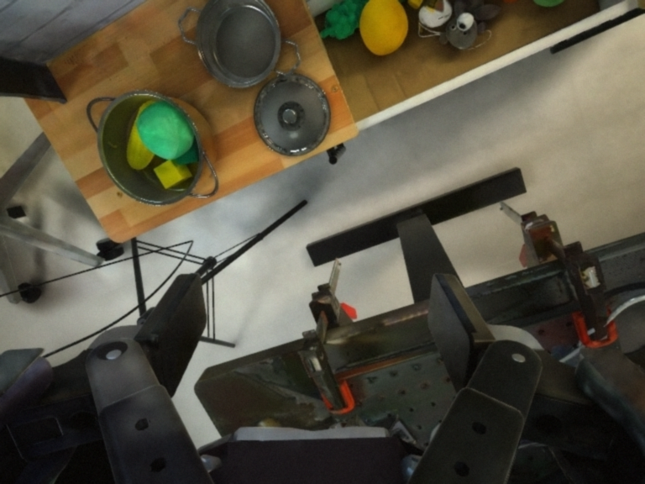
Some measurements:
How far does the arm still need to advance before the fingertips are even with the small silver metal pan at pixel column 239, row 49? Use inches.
15.4 inches
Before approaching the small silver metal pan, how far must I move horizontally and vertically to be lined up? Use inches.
left 3.9 inches; up 4.1 inches
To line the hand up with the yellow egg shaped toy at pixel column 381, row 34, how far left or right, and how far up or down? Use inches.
right 3.0 inches; up 4.8 inches
